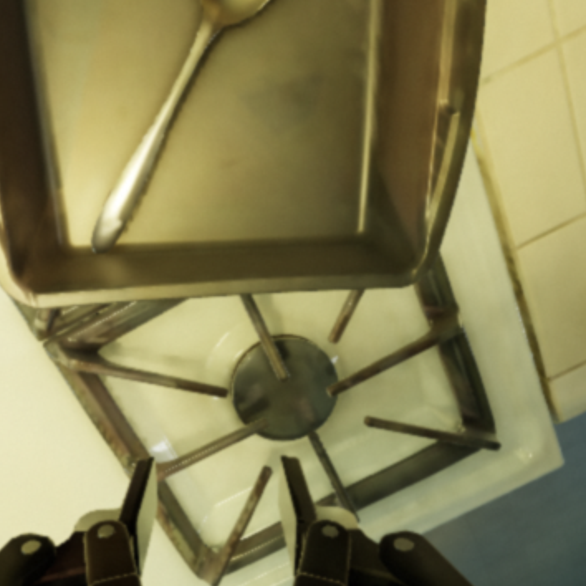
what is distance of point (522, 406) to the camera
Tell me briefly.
Close to 38.5 centimeters.
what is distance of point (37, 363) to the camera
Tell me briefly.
Close to 28.4 centimeters.
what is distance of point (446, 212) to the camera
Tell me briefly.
Close to 25.3 centimeters.
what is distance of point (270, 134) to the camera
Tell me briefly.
Close to 26.8 centimeters.
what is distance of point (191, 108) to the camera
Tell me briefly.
Close to 25.4 centimeters.
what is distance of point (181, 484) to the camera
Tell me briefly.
Close to 34.3 centimeters.
